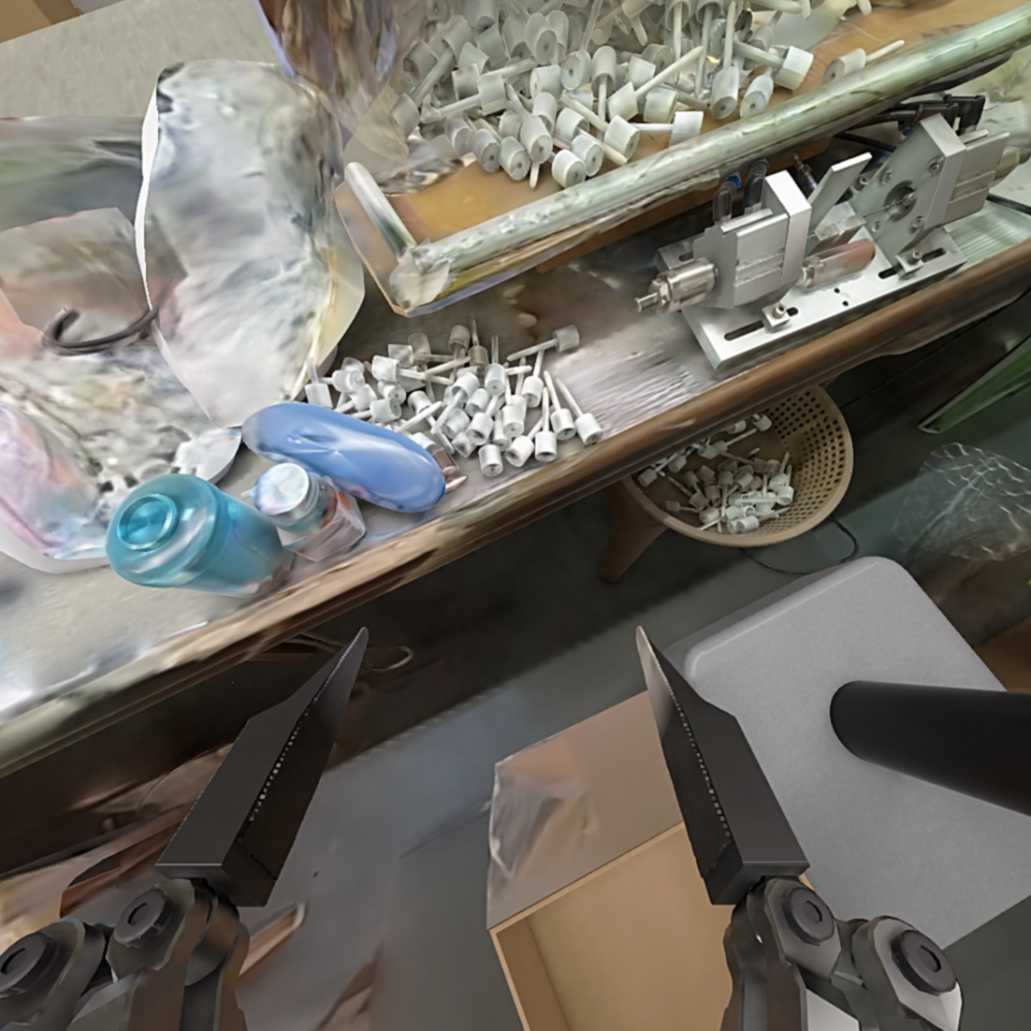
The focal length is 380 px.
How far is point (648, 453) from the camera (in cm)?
36.2
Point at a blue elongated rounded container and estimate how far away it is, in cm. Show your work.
Location: (309, 444)
Opposite edges: (254, 413), (444, 492)
Size in the image = √((444 − 254)² + (492 − 413)²) = 206 px
Physical size ≈ 17.2 cm
Depth = focal length × physical size ÷ size in the image = 380 × 17.2 ÷ 206 = 31.7 cm
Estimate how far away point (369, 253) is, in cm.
30.8
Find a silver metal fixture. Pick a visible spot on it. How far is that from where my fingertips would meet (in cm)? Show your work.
Where the fingertips would meet: at (501, 626), depth ≈ 12.2 cm
Silver metal fixture: at (901, 203), depth ≈ 35.2 cm
Forward = object depth − fingertip depth = 35.2 − 12.2 = 23.0 cm
Right of the fingertips ≈ 35.5 cm
Down from the fingertips ≈ -33.4 cm
Distance = √(forward² + right² + down²) = √(23.0² + 35.5² + (-33.4)²) = 53.9 cm
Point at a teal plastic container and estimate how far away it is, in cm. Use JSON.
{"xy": [264, 556], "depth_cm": 30.6}
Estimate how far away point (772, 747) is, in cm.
64.5
